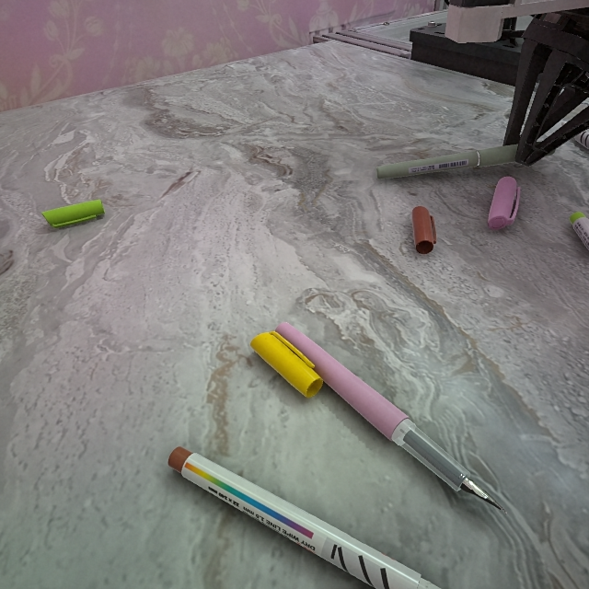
**Depth to the pale green pen cap near [507, 153], please.**
35.2 centimetres

**Depth to the pink pen cap near [502, 214], please.**
29.2 centimetres

**Depth to the white pen near [340, 556], please.**
14.8 centimetres

